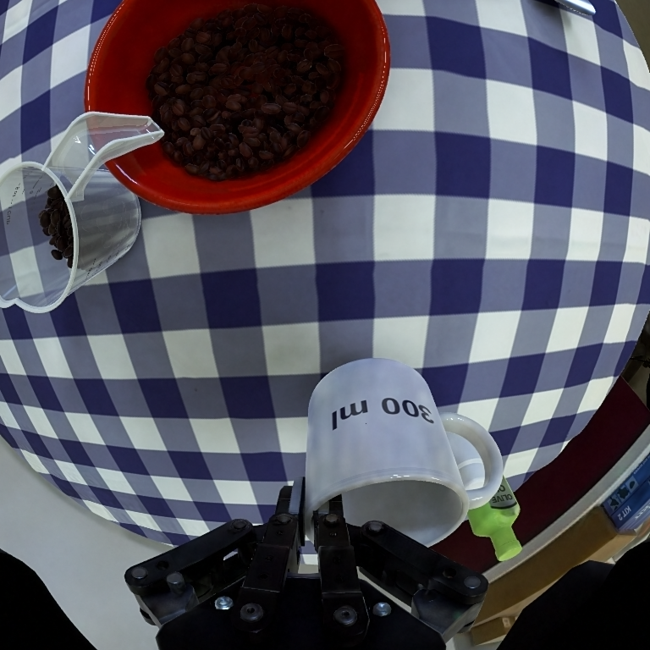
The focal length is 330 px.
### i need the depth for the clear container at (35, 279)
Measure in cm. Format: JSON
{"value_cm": 15.1}

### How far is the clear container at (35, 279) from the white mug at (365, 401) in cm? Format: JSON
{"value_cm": 21.6}

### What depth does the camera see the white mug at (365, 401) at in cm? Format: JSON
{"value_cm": 16.7}

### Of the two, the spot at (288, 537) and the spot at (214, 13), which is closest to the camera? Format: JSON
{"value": "spot at (288, 537)"}

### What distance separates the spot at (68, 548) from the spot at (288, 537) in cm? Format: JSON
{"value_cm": 59.9}

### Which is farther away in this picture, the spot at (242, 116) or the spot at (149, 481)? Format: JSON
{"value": "spot at (149, 481)"}

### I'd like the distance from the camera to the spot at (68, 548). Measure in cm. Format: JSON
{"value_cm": 36.4}

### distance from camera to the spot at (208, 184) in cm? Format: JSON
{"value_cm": 16.8}

